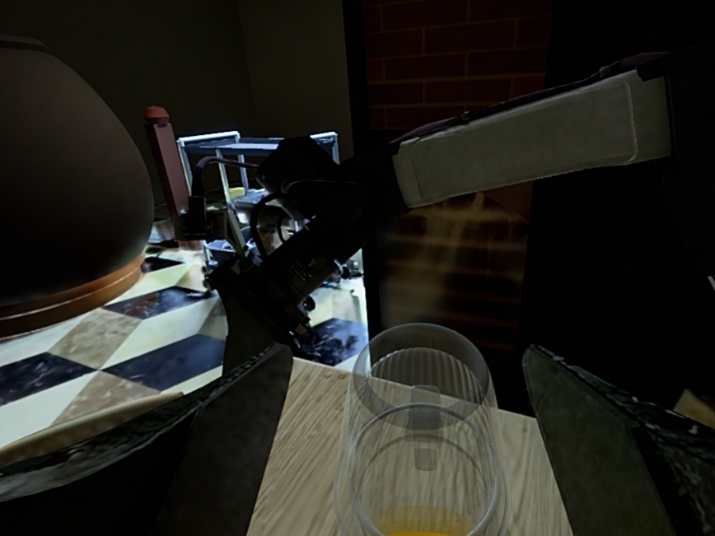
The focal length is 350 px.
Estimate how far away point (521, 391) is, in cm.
124.3
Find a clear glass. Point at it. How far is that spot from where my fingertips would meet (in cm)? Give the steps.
Where the fingertips would meet: at (405, 342), depth ≈ 12.5 cm
Clear glass: at (416, 442), depth ≈ 12.4 cm
Ahead = object depth - fingertip depth = 12.4 - 12.5 = -0.1 cm
Right of the fingertips ≈ 0.4 cm
Down from the fingertips ≈ 3.5 cm
Straight-line distance = √(ahead² + right² + down²) = √((-0.1)² + 0.4² + 3.5²) = 3.5 cm
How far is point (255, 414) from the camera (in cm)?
10.0
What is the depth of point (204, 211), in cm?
30.7
